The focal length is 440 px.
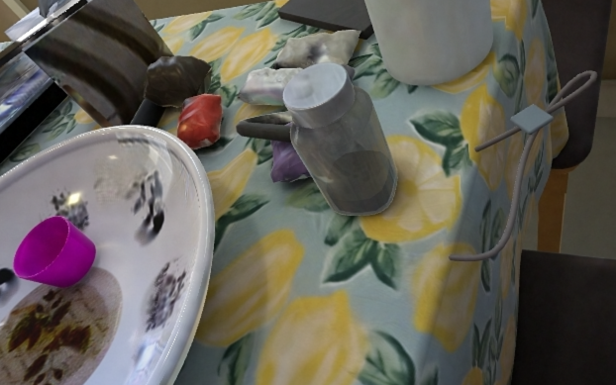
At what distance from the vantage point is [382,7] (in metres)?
0.327

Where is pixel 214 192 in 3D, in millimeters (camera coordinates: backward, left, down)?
(-393, 84, 0)

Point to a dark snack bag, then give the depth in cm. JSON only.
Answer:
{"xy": [187, 83], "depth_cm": 45.7}

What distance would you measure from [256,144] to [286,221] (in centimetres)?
10.4

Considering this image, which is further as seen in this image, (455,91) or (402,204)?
(455,91)

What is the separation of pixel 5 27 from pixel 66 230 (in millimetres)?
2224

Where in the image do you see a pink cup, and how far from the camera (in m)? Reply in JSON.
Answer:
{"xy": [56, 240], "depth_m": 0.391}

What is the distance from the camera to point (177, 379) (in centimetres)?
29.3

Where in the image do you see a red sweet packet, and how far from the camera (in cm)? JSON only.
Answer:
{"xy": [205, 114], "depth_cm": 42.0}

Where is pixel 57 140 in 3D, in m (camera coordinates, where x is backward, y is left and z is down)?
(-0.578, 0.328, -0.069)

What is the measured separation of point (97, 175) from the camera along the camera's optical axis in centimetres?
41.3

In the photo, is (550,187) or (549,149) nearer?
(549,149)

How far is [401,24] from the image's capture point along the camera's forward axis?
0.329m

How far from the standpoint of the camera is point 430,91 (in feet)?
1.195

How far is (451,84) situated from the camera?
0.360 metres

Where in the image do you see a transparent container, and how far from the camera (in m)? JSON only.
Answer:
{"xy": [365, 168], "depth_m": 0.273}

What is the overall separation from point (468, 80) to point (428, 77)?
32 mm

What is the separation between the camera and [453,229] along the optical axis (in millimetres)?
282

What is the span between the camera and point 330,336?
10.62 inches

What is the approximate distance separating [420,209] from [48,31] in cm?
40.1

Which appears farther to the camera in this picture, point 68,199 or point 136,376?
point 68,199
